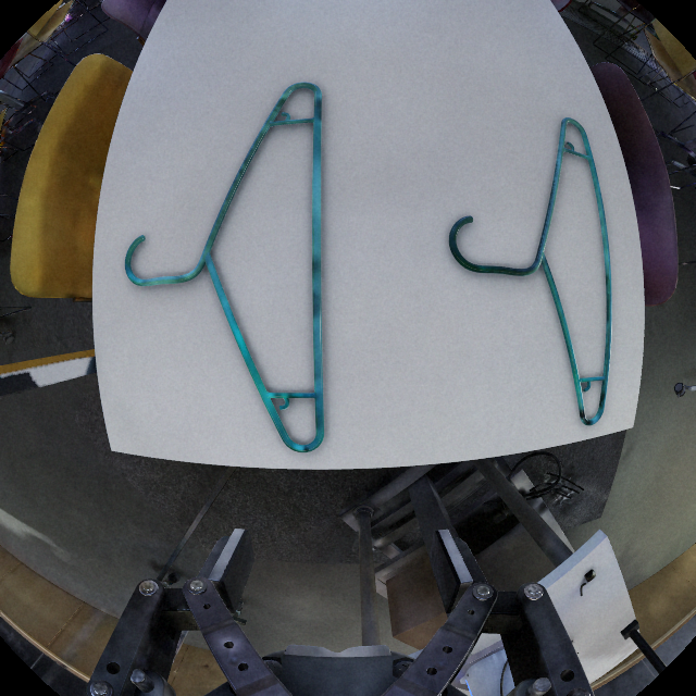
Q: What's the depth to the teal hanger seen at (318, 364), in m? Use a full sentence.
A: The estimated depth of the teal hanger seen at (318, 364) from the camera is 0.297 m.
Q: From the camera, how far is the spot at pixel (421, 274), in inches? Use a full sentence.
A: Seen from the camera, the spot at pixel (421, 274) lies at a depth of 11.7 in.
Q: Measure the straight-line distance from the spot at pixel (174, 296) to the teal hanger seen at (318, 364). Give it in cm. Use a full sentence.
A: Going straight from the spot at pixel (174, 296) to the teal hanger seen at (318, 364) covers 17.4 cm.
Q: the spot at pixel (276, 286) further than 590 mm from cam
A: Nope.
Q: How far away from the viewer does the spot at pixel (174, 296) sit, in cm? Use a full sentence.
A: The spot at pixel (174, 296) sits 29.8 cm from the camera.
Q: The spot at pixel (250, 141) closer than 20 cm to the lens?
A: Nope.
